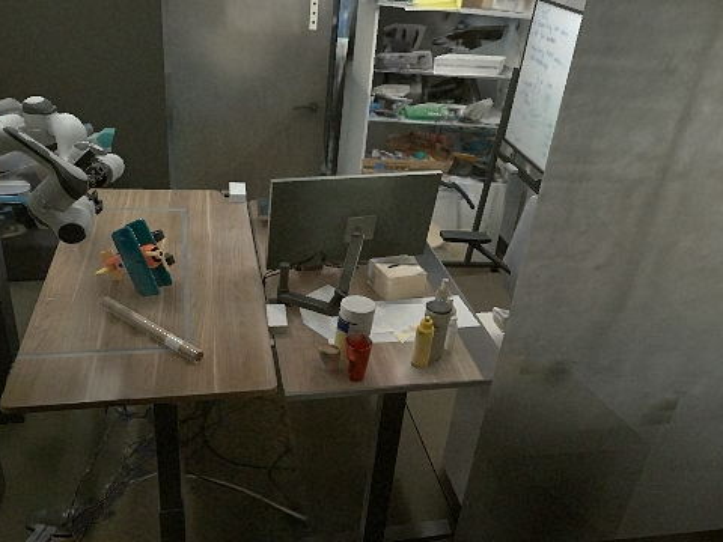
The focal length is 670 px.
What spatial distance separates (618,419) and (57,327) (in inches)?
74.50

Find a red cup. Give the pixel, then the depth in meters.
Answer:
(356,360), 2.034 meters

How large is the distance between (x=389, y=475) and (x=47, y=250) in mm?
2550

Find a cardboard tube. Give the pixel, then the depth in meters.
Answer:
(139, 322), 2.127 meters

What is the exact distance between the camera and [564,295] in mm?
1996

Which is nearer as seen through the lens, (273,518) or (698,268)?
(698,268)

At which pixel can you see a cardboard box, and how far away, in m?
(401, 288), 2.508 m

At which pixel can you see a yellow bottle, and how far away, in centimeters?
(419,342), 210.8 centimeters

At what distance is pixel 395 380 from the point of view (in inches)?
82.80

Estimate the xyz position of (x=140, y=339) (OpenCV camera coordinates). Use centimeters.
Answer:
(-68.9, 21.4, 210.1)

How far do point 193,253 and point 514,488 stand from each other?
149.3cm

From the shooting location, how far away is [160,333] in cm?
208.3

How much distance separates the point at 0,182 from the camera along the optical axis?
3601mm

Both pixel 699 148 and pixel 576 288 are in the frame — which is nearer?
pixel 699 148

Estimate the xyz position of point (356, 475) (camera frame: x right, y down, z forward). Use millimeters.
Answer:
(-22, 871, 2851)

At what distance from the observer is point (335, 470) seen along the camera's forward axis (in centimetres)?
286.3

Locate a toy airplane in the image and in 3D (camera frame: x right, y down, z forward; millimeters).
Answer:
(142,250), at (-732, -68, 2247)

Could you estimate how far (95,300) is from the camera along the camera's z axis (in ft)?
7.441

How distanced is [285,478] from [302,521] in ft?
0.769

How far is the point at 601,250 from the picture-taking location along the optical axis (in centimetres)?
193.7

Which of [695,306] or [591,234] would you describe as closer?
[591,234]

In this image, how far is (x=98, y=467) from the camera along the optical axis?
2.760 metres
